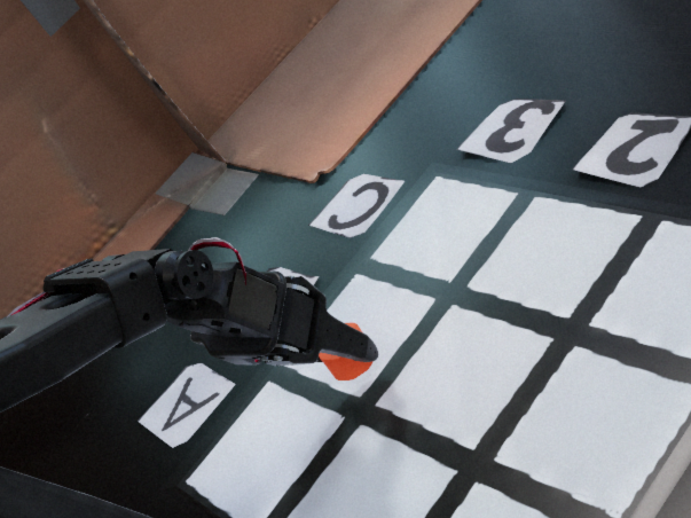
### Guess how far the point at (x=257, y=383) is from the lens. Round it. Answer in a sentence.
The point at (x=257, y=383) appears at a camera distance of 73 centimetres.

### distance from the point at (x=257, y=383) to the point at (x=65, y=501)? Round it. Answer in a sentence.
The straight-line distance between the point at (x=257, y=383) and the point at (x=65, y=501) is 28 centimetres.

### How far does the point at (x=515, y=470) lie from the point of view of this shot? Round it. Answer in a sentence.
The distance between the lens and the point at (x=515, y=470) is 56 centimetres.

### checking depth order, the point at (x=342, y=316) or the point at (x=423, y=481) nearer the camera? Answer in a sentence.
Looking at the point at (x=342, y=316) and the point at (x=423, y=481), the camera sits closer to the point at (x=423, y=481).

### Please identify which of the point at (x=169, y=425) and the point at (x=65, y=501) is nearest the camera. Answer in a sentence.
Looking at the point at (x=169, y=425) and the point at (x=65, y=501), what sits nearer the lens is the point at (x=65, y=501).

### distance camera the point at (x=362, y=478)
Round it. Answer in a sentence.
The estimated depth of the point at (x=362, y=478) from the camera is 62 centimetres.

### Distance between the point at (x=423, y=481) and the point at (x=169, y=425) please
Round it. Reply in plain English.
Straight-line distance, the point at (x=423, y=481) to the point at (x=169, y=425): 23 centimetres.

